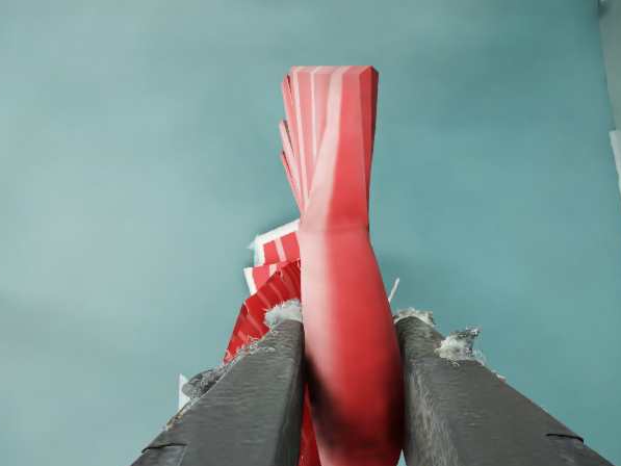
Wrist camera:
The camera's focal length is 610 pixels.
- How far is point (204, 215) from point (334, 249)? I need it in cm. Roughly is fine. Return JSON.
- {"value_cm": 49}
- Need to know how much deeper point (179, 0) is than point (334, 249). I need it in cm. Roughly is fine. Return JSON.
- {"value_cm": 54}
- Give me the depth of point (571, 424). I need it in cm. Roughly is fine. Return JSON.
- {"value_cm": 53}
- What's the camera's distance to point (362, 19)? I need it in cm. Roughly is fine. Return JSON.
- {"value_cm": 63}
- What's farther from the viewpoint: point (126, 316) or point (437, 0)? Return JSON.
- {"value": "point (437, 0)"}
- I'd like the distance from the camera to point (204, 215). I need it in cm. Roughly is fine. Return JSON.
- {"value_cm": 57}
